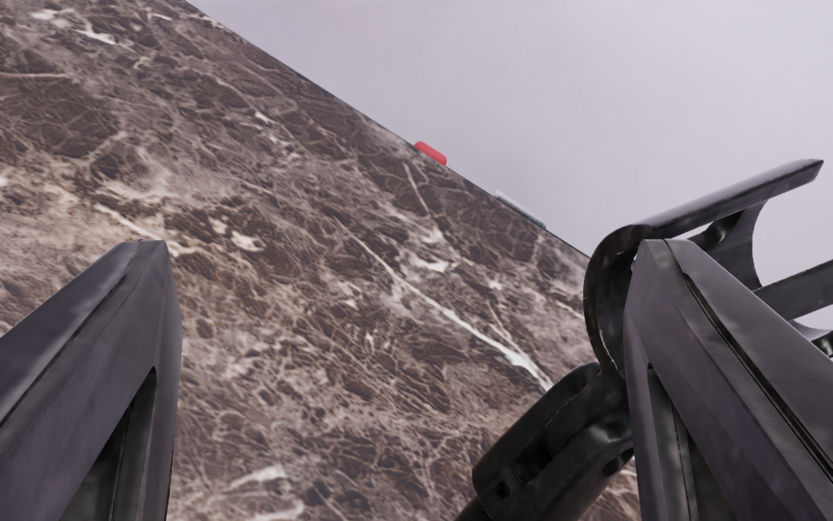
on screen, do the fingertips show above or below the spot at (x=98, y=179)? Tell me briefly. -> In the image, the fingertips are below the spot at (x=98, y=179).
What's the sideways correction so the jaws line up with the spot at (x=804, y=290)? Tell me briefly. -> 67 millimeters right or so.
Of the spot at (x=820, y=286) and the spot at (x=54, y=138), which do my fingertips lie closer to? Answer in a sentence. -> The answer is the spot at (x=820, y=286).
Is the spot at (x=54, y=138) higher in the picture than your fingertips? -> Yes.
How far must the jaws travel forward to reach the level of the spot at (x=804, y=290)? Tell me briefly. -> Roughly 36 millimeters.
